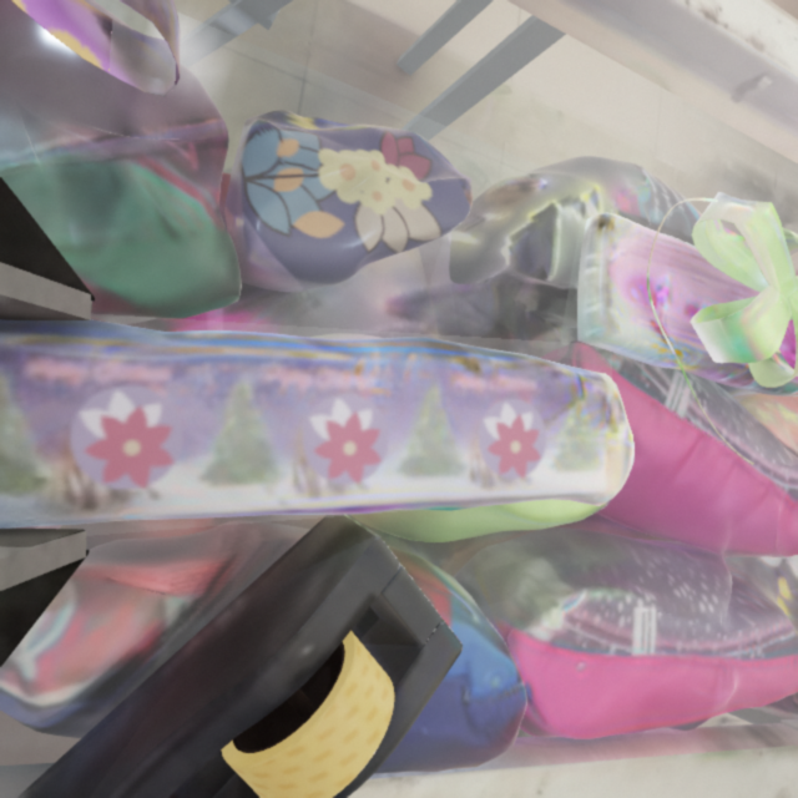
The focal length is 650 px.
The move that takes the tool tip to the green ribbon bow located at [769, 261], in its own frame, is 23.9 cm to the right, 7.0 cm up and 14.1 cm forward.
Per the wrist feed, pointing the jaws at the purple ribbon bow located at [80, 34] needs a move up.
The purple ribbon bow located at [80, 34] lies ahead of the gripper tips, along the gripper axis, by 5.2 cm.
